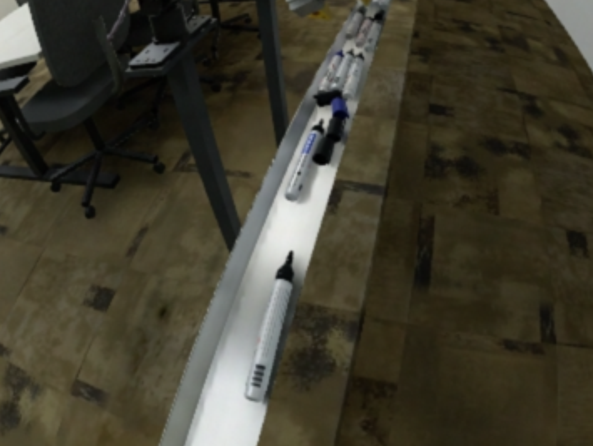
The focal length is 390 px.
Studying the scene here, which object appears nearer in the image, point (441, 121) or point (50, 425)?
point (50, 425)

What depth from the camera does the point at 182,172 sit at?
66.18 inches

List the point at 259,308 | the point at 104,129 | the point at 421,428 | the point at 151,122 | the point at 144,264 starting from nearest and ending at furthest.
the point at 259,308, the point at 421,428, the point at 144,264, the point at 151,122, the point at 104,129

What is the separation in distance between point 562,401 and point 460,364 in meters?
0.355

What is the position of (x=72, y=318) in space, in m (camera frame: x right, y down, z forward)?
(-0.836, 0.330, 1.273)

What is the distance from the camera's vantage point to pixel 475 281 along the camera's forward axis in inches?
47.19

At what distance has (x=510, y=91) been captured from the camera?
1.907 metres

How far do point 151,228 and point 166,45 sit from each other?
0.993m

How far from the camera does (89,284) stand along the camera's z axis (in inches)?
53.51

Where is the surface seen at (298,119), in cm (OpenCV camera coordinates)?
(0.1, -12.0, 44.6)

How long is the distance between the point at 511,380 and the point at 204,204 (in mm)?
1265

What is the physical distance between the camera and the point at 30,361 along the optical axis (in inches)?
46.17

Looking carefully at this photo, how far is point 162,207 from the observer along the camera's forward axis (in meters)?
1.560

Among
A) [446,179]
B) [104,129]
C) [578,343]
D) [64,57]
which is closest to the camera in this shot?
[578,343]

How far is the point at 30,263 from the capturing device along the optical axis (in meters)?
1.467

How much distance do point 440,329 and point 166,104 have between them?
1813 millimetres

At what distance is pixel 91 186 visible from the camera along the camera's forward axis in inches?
61.51

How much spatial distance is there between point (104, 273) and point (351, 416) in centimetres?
103.3

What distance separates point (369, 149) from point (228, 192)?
86.4cm

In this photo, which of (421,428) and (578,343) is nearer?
(421,428)

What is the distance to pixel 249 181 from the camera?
1.596 m

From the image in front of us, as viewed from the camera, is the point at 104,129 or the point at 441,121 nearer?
the point at 441,121

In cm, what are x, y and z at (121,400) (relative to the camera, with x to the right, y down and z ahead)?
(-56.4, 53.6, 106.8)
